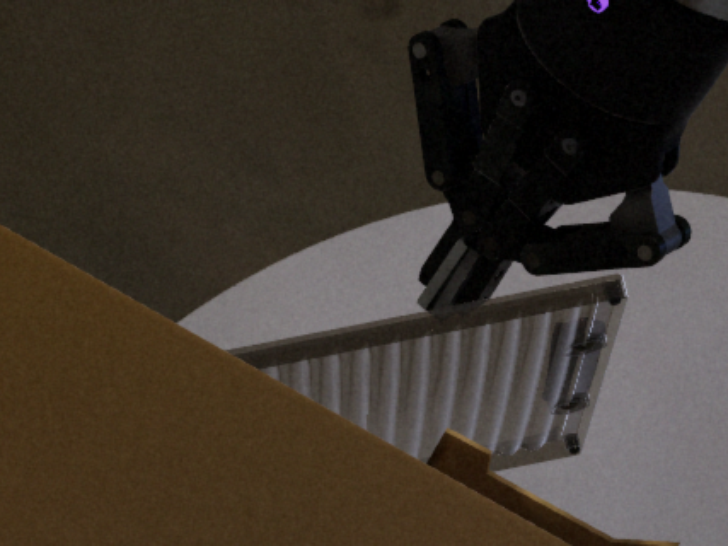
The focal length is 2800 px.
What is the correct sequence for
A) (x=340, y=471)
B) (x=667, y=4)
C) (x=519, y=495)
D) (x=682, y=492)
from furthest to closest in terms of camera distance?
(x=682, y=492) > (x=667, y=4) > (x=519, y=495) > (x=340, y=471)

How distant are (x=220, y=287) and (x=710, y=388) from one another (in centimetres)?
87.1

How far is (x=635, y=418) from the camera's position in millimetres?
1820

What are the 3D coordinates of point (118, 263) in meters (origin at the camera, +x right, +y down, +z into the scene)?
(-0.230, -0.009, 2.627)

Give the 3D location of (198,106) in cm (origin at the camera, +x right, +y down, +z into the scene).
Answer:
(-15.8, -15.9, 268.1)

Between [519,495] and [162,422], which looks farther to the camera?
[519,495]

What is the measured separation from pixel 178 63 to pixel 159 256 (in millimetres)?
198

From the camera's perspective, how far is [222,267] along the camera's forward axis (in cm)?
262.6

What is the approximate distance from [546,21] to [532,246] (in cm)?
9.6

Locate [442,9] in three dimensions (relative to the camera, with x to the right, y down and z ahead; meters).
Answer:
(0.076, -0.255, 2.716)

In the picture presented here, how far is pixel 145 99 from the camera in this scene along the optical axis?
105.65 inches

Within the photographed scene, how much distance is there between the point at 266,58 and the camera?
269.8cm

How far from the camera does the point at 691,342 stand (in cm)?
183.8

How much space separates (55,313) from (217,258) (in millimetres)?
2046

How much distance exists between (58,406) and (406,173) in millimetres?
2088

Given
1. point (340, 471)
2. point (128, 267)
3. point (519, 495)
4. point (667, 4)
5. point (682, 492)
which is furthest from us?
point (128, 267)

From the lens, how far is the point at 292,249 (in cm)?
263.1

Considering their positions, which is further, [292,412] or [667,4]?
[667,4]

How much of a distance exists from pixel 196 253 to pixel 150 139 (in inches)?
4.92

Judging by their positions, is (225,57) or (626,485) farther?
(225,57)

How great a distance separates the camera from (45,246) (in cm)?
263.3

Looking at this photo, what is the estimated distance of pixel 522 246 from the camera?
3.331ft

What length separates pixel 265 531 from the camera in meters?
0.568
